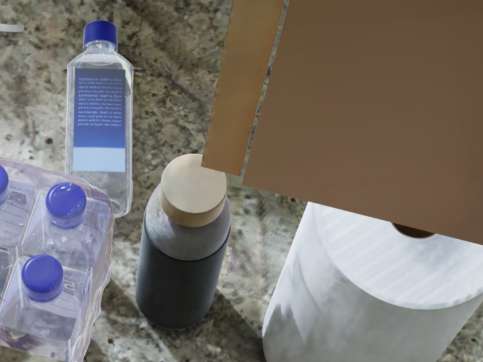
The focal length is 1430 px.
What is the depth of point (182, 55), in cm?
135.0
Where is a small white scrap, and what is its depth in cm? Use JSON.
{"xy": [7, 27], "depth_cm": 134.5}
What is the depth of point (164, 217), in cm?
106.5
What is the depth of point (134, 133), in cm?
131.1
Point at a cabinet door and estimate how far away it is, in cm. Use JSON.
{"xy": [263, 22], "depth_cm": 53.3}
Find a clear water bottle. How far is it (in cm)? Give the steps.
Pixel: (93, 156)
Edges: (65, 129), (132, 129)
Apparent size = 132 - 65 = 67 px
Real size ≈ 5.8 cm
Distance from the camera = focal length × real size / apparent size = 1430 × 5.8 / 67 = 123.8 cm
